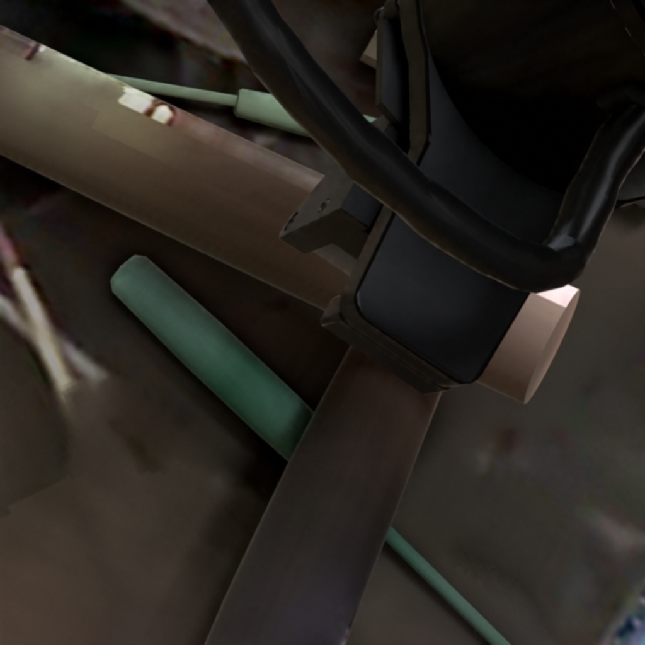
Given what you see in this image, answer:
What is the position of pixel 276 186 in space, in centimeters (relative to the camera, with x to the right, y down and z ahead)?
(-1.2, -3.6, 42.3)

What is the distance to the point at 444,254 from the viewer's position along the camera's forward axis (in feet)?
0.880

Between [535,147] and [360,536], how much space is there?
0.564ft

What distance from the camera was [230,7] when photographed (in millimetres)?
199

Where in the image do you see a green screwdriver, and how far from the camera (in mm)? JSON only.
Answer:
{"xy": [251, 375], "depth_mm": 452}

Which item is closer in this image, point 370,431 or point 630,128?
point 630,128

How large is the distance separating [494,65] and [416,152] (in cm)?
2.2

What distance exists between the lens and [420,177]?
215mm

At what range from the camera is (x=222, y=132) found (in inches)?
17.11

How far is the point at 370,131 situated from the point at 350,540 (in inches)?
8.52

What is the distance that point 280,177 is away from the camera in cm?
42.4

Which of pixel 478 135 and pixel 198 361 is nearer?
pixel 478 135

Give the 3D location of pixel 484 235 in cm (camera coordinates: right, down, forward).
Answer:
(2.2, -1.2, 22.1)

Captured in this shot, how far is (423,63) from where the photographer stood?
27.3cm

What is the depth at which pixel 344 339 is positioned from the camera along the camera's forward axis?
275 mm

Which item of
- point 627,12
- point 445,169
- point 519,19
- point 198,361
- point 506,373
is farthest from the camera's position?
point 198,361

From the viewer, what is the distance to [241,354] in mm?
454
